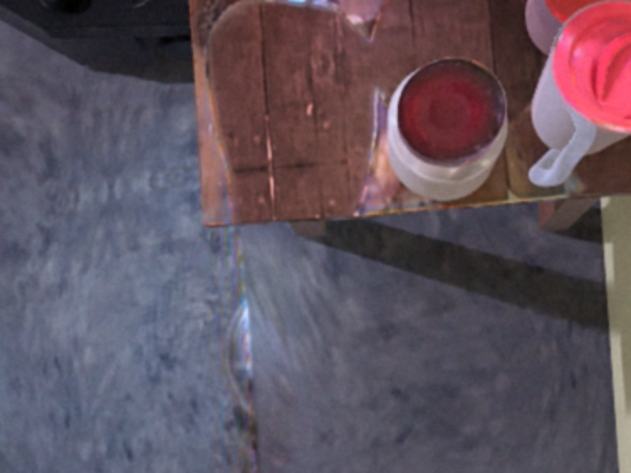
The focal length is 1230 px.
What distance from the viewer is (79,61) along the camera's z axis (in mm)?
2194

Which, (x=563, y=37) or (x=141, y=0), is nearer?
(x=141, y=0)

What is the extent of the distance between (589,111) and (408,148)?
7.26 inches

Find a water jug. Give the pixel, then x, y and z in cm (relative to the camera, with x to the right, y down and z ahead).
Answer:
(549,113), at (24.1, -12.7, 124.5)

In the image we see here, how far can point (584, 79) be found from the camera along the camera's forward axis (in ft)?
3.806

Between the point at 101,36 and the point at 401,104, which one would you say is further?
the point at 101,36

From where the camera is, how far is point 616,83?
1158 mm

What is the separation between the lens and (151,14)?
1.964m

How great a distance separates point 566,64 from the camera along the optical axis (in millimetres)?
1155

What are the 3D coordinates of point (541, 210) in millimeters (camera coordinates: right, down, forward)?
(395, -46, 2121)

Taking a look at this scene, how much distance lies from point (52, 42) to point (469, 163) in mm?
1119

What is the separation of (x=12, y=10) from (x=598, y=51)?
112.6 centimetres

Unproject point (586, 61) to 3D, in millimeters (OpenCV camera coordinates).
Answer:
(261, -169, 1162)

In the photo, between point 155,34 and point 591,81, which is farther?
point 155,34

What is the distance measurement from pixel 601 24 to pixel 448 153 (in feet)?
0.636

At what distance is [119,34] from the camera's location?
2.015 metres

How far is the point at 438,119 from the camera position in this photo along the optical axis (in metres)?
1.198

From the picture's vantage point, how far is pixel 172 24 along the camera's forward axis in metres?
1.963
